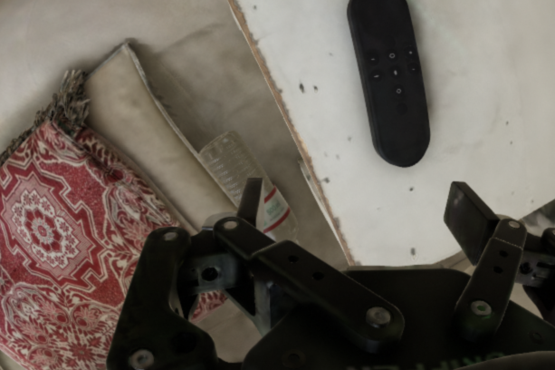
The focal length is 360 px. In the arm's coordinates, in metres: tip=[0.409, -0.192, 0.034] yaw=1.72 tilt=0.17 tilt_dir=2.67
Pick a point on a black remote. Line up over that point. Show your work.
Black remote: pixel (383, 32)
Spot straight below the gripper: (330, 160)
Error right in the picture ≈ 0.025 m
Error up in the picture ≈ 0.079 m
Picture right, in the arm's axes = (cos(yaw), sin(yaw)) = (cos(1.72), sin(1.72)) = (-0.149, 0.989)
Picture up, in the arm's axes = (-sin(yaw), cos(yaw)) = (-0.989, -0.149)
Move = error right × picture right + error up × picture up = 0.025 × (-0.149, 0.989) + 0.079 × (-0.989, -0.149) = (-0.082, 0.013) m
Target = tip + move = (0.409, -0.192) + (-0.082, 0.013) = (0.327, -0.179) m
Length of the move = √((-0.082)² + 0.013²) = 0.083 m
Lined up before moving (within 0.02 m)? 0.083 ≥ 0.02, so no
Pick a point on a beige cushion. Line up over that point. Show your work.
Beige cushion: pixel (166, 158)
Spot straight below the gripper: (330, 160)
Error right in the picture ≈ -0.155 m
Error up in the picture ≈ -0.039 m
Picture right, in the arm's axes = (cos(yaw), sin(yaw)) = (cos(1.72), sin(1.72)) = (-0.149, 0.989)
Picture up, in the arm's axes = (-sin(yaw), cos(yaw)) = (-0.989, -0.149)
Move = error right × picture right + error up × picture up = -0.155 × (-0.149, 0.989) + (-0.039) × (-0.989, -0.149) = (0.062, -0.147) m
Target = tip + move = (0.409, -0.192) + (0.062, -0.147) = (0.471, -0.339) m
Length of the move = √(0.062² + (-0.147)²) = 0.160 m
Lined up before moving (within 0.02 m)? 0.160 ≥ 0.02, so no
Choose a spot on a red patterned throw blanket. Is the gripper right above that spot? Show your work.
Red patterned throw blanket: pixel (71, 262)
Spot straight below the gripper: (330, 160)
Error right in the picture ≈ -0.293 m
Error up in the picture ≈ -0.156 m
Picture right, in the arm's axes = (cos(yaw), sin(yaw)) = (cos(1.72), sin(1.72)) = (-0.149, 0.989)
Picture up, in the arm's axes = (-sin(yaw), cos(yaw)) = (-0.989, -0.149)
Move = error right × picture right + error up × picture up = -0.293 × (-0.149, 0.989) + (-0.156) × (-0.989, -0.149) = (0.198, -0.267) m
Target = tip + move = (0.409, -0.192) + (0.198, -0.267) = (0.607, -0.459) m
Length of the move = √(0.198² + (-0.267)²) = 0.332 m
Lined up (within 0.02 m)? 0.332 ≥ 0.02, so no
